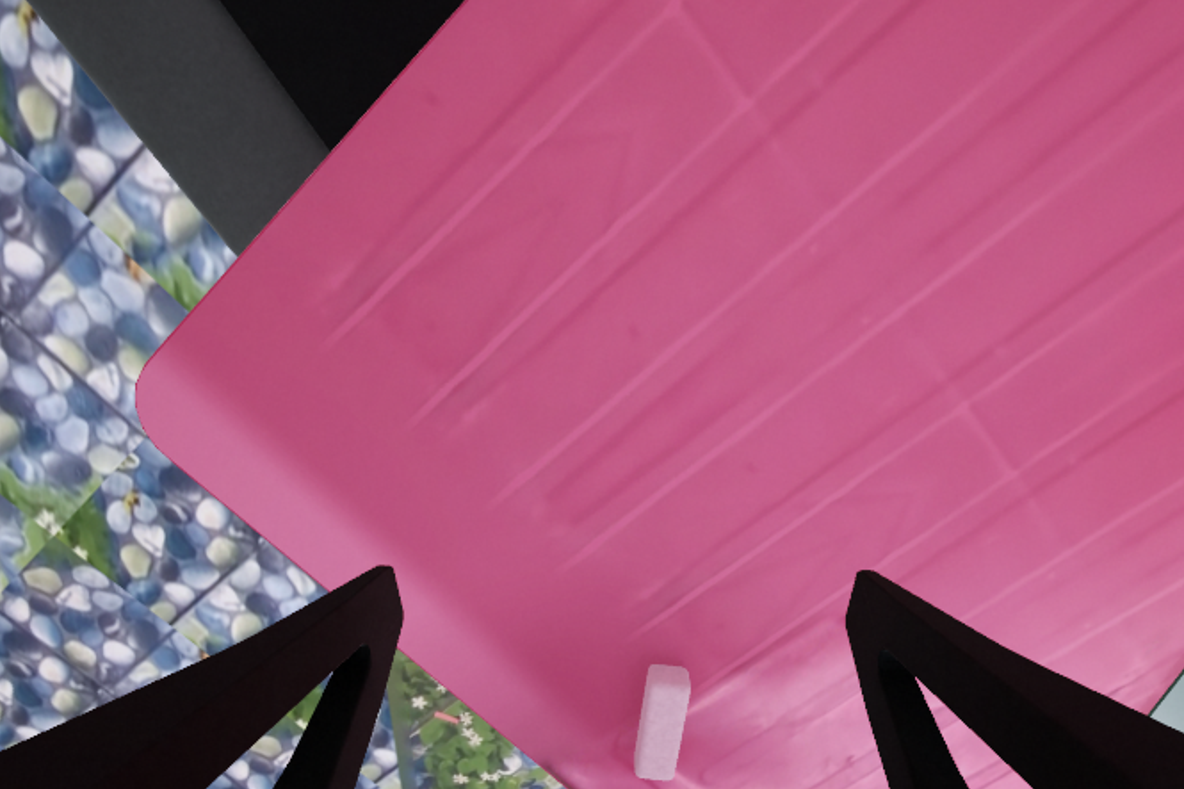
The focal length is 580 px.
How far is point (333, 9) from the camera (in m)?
0.43
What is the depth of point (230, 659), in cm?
7.4
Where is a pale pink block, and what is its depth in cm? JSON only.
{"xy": [654, 731], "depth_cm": 23.5}
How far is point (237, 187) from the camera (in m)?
0.47
